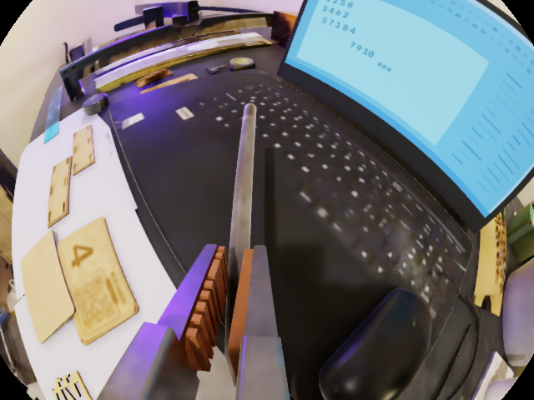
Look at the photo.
How far should you strafe to line up with the white paper sheet at (92,193)?
A) 17.4 centimetres left B) 17.4 centimetres right
=> A)
What is the remaining forward travel for the fingers to reach the plain tan wooden panel at (47,294)?
=> 1.3 centimetres
Is it the tan wooden panel at (114,298) or the tan wooden side strip at (55,202) that's closer to the gripper fingers?
A) the tan wooden panel B) the tan wooden side strip
=> A)
Give me the side offset to the plain tan wooden panel at (47,294), measured from the fingertips.
A) 19.1 centimetres right B) 19.1 centimetres left
=> B)
